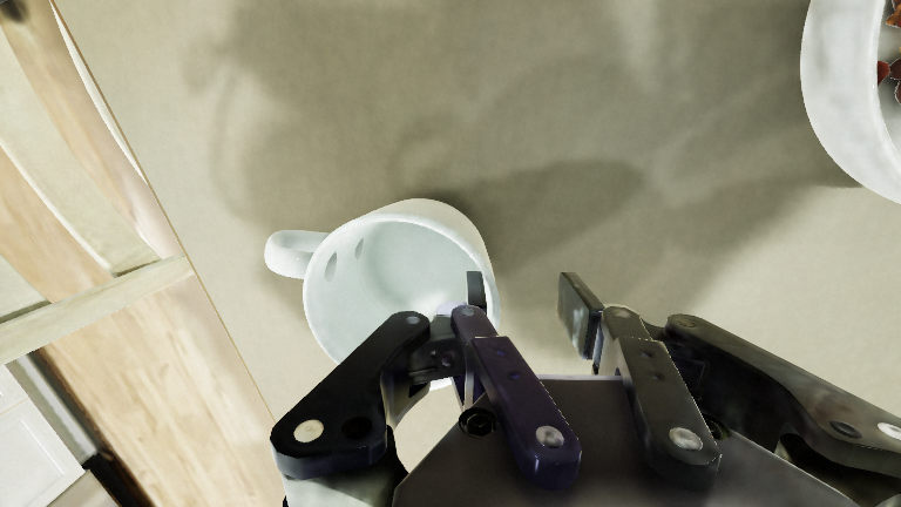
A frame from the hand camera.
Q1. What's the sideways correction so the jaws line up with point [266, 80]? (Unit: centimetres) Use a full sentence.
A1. Compared with the fingertips, point [266, 80] sits off to the side by 13.6 cm left.

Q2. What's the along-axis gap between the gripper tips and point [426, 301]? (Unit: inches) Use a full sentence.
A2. Depth-wise, along the approach, point [426, 301] lies in front of the fingers by 2.1 in.

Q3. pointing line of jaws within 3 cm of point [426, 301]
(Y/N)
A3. N

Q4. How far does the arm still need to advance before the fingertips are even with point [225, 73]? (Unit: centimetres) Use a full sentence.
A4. Moving straight along its axis, the tool tip reaches the level of point [225, 73] after 7.6 cm.

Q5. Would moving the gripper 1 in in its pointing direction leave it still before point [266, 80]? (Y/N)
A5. Y

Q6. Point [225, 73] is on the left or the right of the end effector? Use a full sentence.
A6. From the hand's current position, point [225, 73] is to the left.

